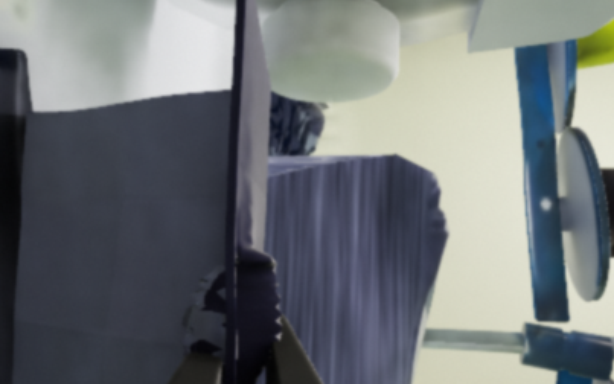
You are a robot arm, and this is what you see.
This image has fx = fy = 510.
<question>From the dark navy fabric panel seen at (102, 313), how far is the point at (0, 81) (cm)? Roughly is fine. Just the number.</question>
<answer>9</answer>
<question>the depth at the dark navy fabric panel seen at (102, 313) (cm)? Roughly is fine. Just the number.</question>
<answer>14</answer>
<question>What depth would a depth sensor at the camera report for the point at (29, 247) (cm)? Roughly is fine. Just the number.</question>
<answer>16</answer>
